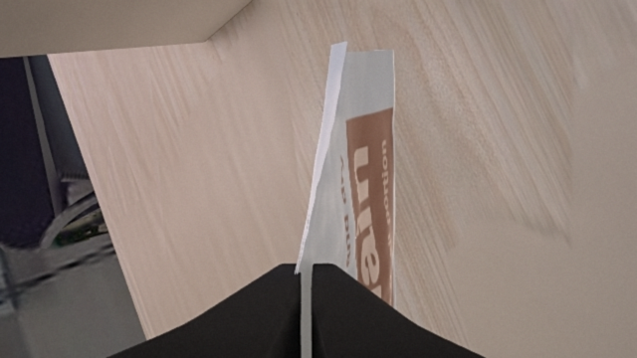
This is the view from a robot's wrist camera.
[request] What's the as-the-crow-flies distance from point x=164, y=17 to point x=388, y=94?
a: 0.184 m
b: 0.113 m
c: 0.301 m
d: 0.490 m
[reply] a
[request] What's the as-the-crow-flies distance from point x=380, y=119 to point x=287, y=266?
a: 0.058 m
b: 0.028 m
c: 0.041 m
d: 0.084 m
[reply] c
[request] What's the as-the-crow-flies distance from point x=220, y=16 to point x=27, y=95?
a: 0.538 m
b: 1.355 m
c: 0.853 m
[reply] b
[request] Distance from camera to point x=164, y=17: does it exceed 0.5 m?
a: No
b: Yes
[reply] a
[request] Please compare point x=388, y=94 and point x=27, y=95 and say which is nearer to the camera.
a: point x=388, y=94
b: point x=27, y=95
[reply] a
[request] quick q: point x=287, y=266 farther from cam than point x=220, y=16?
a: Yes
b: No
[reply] b
